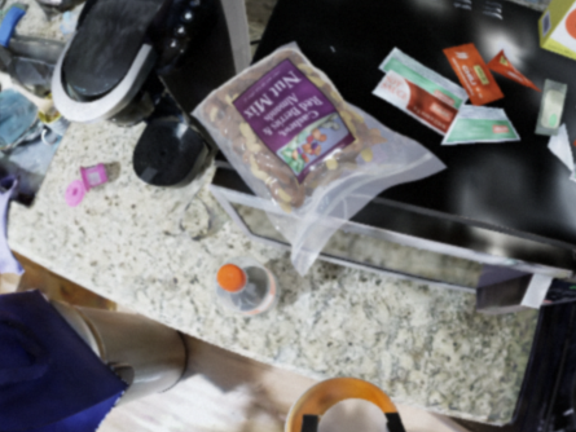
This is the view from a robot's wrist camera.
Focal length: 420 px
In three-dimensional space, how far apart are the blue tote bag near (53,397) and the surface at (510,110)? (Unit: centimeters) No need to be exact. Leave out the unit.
81
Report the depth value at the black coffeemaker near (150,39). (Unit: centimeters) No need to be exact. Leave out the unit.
45
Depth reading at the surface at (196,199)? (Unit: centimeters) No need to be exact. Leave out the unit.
71
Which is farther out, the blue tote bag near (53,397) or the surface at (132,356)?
surface at (132,356)
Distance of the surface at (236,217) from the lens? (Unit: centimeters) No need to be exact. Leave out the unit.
51
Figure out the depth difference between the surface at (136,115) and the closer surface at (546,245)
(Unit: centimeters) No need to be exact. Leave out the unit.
15
